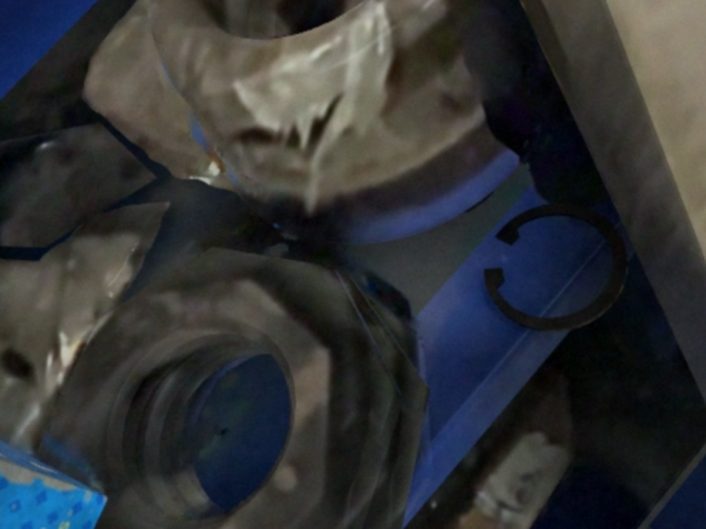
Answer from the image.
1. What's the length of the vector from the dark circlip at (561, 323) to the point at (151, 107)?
19.4 cm
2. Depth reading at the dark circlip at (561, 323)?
27.3 cm
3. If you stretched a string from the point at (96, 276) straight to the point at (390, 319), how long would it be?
12.5 cm
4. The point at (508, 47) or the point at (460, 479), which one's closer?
the point at (508, 47)
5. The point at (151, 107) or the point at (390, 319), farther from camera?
the point at (151, 107)
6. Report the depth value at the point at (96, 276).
33.5 cm
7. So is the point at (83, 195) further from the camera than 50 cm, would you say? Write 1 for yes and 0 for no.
0
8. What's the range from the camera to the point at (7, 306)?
33.1 cm
